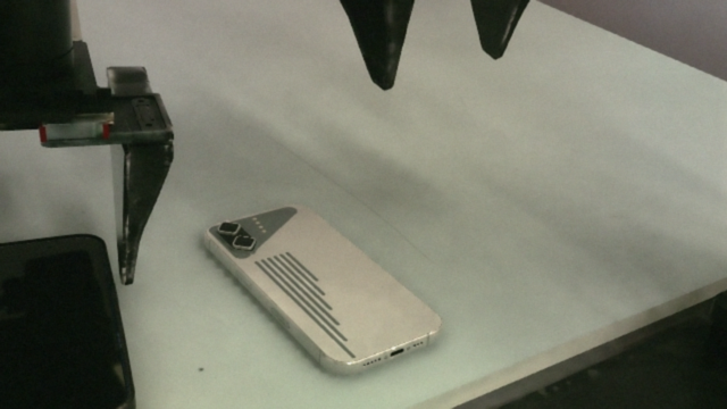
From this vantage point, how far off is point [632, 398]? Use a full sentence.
By my estimate, point [632, 398] is 45.8 cm from the camera.
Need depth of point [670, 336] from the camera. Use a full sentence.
Point [670, 336] is at a depth of 50.5 cm.
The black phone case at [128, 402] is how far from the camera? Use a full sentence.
The distance from the camera to the black phone case at [128, 402] is 41.0 cm.
